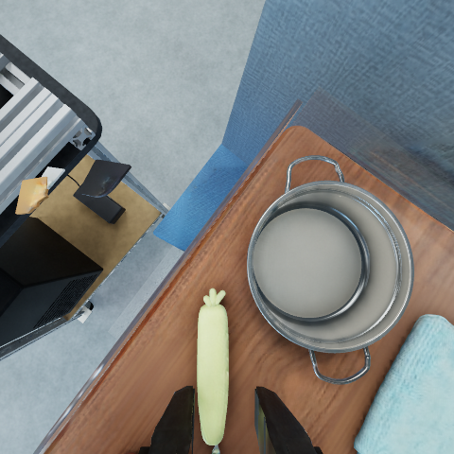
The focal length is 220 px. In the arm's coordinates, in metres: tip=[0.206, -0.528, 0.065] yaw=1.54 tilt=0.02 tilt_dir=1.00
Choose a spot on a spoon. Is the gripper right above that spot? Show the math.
Spoon: at (214, 433)
Going straight down, the gripper lands at: (223, 398)
Offset right in the image: about -0.006 m
Offset up in the image: about -0.020 m
Image right, in the arm's axes = (cos(yaw), sin(yaw)) = (cos(1.54), sin(1.54)) = (0.031, 1.000)
Image up, in the arm's axes = (-sin(yaw), cos(yaw)) = (-1.000, 0.031)
Move = offset right * image right + offset up * image up = -0.006 * (0.031, 1.000) + (-0.020) * (-1.000, 0.031) = (0.020, -0.007) m
Goal = tip + move = (0.206, -0.528) + (0.020, -0.007) = (0.226, -0.535) m
Distance to move = sqrt(0.020^2 + (-0.007)^2) = 0.021 m
Lined up (within 0.02 m)? 0.021 >= 0.02, so no
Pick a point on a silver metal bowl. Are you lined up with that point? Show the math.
Silver metal bowl: at (343, 258)
Going straight down, the gripper lands at: (223, 398)
Offset right in the image: about 0.089 m
Offset up in the image: about 0.086 m
Image right, in the arm's axes = (cos(yaw), sin(yaw)) = (cos(1.54), sin(1.54)) = (0.031, 1.000)
Image up, in the arm's axes = (-sin(yaw), cos(yaw)) = (-1.000, 0.031)
Move = offset right * image right + offset up * image up = 0.089 * (0.031, 1.000) + 0.086 * (-1.000, 0.031) = (-0.083, 0.092) m
Goal = tip + move = (0.206, -0.528) + (-0.083, 0.092) = (0.123, -0.436) m
Distance to move = sqrt((-0.083)^2 + 0.092^2) = 0.124 m
Lined up (within 0.02 m)? 0.124 >= 0.02, so no
